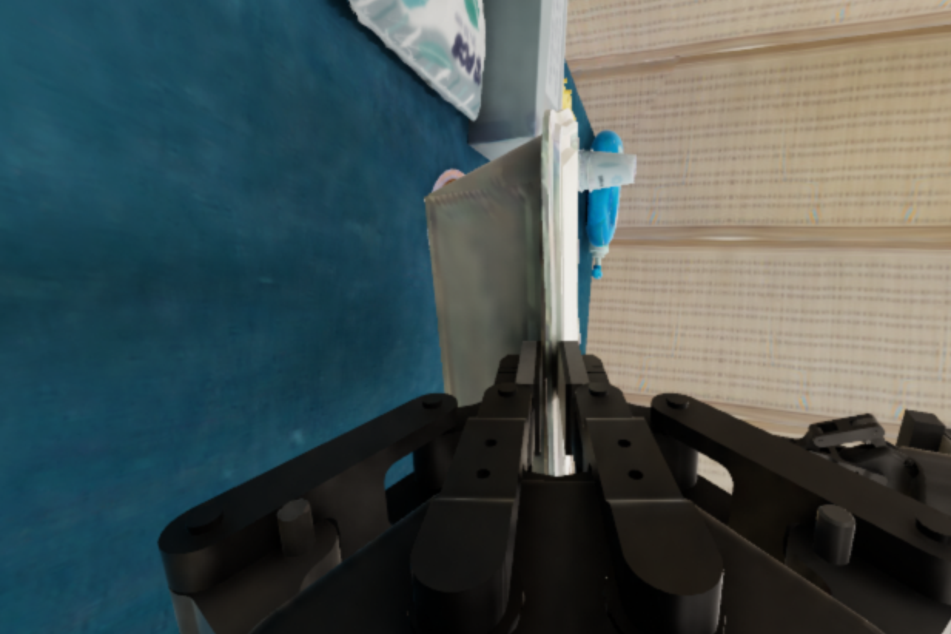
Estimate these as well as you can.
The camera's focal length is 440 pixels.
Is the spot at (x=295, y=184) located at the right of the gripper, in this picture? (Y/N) N
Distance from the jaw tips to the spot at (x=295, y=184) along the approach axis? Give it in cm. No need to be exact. 7 cm
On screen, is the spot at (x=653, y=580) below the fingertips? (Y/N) Y
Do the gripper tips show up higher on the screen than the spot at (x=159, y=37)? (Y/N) N
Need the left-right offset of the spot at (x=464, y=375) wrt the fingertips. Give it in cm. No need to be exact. Left 4 cm
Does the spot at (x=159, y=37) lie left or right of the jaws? Left
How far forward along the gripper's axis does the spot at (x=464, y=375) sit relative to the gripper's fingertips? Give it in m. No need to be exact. 0.03 m
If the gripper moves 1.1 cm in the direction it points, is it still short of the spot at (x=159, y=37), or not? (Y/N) Y
